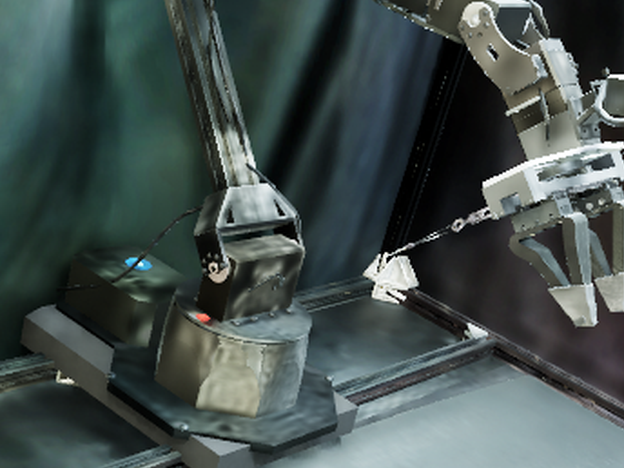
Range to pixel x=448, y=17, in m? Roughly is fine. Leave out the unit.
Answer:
0.92
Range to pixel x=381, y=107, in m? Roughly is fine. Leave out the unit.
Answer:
1.40
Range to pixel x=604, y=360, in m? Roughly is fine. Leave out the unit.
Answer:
1.39
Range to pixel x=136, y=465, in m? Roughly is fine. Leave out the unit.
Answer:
1.03
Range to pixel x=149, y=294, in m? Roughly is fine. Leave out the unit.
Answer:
1.16
